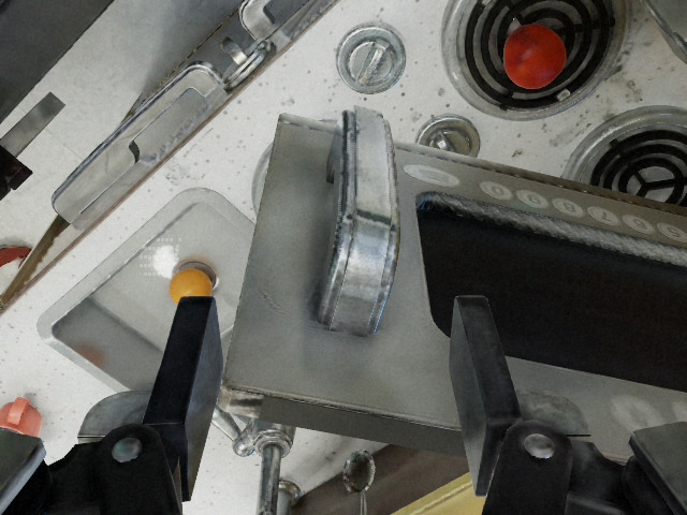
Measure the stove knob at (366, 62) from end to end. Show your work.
Actual size ≈ 3.5 cm
Endpoints: (347, 67), (393, 56)
Apparent size = √((393 − 347)² + (67 − 56)²) = 47 px
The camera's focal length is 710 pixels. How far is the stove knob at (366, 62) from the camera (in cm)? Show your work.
Depth = focal length × actual size / apparent size = 710 × 3.5 / 47 = 52.9 cm
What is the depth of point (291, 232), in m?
0.239
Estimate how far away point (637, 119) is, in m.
0.555
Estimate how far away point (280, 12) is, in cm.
67.9
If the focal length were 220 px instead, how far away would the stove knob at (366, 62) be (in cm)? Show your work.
Depth = focal length × actual size / apparent size = 220 × 3.5 / 47 = 16.4 cm
